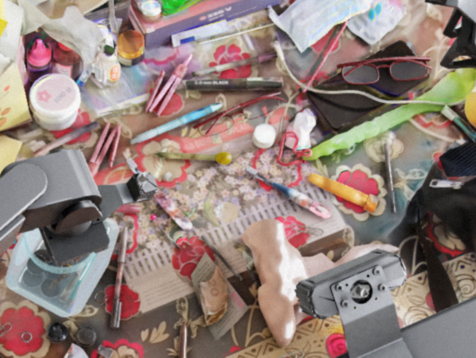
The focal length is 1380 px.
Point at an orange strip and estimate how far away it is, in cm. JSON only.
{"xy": [323, 181], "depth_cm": 187.4}
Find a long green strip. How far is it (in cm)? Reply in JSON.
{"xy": [378, 123], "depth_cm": 192.0}
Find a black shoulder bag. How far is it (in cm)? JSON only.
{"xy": [446, 198], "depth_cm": 181.2}
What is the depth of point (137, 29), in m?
1.969
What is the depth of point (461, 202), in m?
1.826
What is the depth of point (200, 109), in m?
1.918
